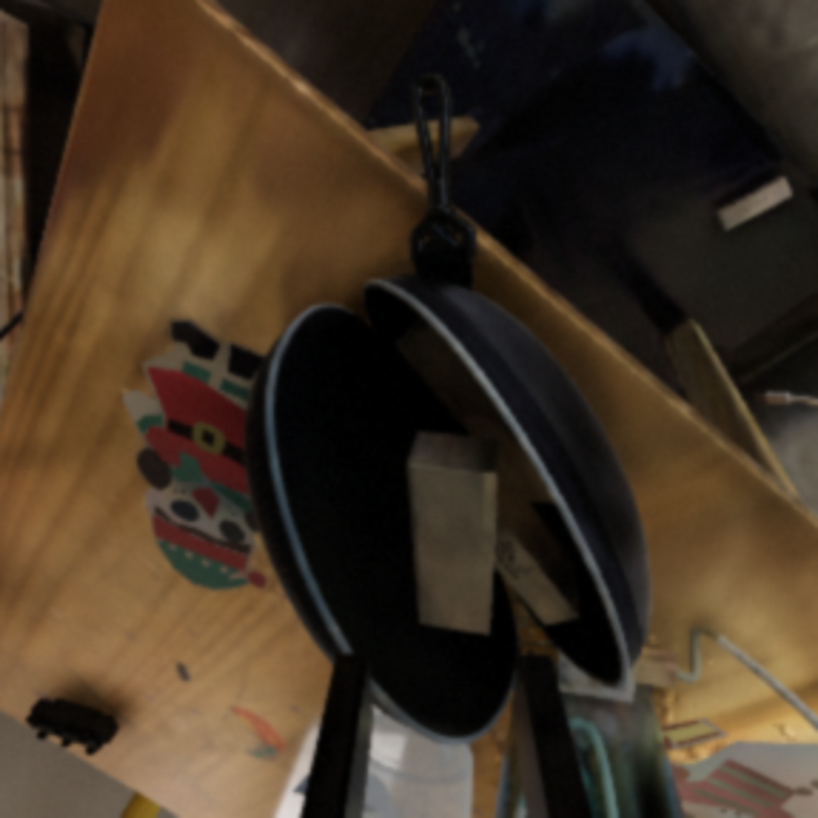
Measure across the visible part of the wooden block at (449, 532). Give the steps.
Actual span ≈ 2.5 cm
Opposite edges: (410, 530), (495, 535)
Span in the image = √((495 − 410)² + (535 − 530)²) = 85 px
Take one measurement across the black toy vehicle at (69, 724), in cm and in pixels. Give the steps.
Actual span ≈ 7.1 cm
Opposite edges: (31, 712), (112, 738)
Span in the image = √((112 − 31)² + (738 − 712)²) = 85 px
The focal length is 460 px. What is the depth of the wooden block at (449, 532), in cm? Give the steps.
Depth = focal length × actual span / span in the image = 460 × 2.5 / 85 = 13.5 cm
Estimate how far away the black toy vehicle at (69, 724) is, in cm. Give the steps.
Depth = focal length × actual span / span in the image = 460 × 7.1 / 85 = 38.4 cm
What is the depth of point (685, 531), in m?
0.178
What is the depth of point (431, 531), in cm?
13.7
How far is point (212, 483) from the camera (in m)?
0.224
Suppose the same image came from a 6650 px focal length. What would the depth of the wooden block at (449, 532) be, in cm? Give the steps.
Depth = focal length × actual span / span in the image = 6650 × 2.5 / 85 = 195.6 cm
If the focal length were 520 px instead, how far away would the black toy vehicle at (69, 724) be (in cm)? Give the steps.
Depth = focal length × actual span / span in the image = 520 × 7.1 / 85 = 43.4 cm
